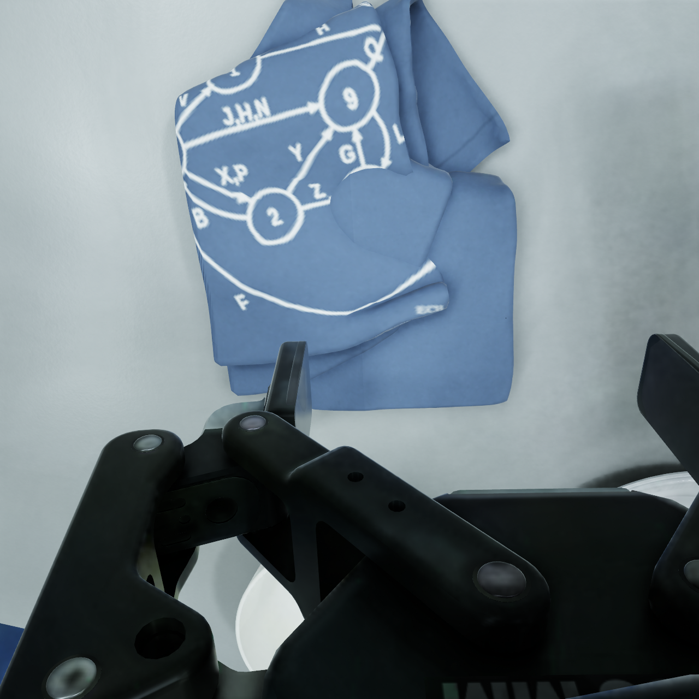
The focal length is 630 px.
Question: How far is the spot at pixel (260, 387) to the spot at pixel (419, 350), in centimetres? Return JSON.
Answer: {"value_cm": 10}

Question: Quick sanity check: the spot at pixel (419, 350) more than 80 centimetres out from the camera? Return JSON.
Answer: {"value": false}

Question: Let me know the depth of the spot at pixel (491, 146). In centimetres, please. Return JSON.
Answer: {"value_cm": 34}

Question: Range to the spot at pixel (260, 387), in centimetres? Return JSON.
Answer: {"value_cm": 39}

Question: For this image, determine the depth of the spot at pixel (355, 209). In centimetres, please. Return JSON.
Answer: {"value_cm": 33}

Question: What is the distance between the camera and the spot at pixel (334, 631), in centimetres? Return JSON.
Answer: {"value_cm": 8}

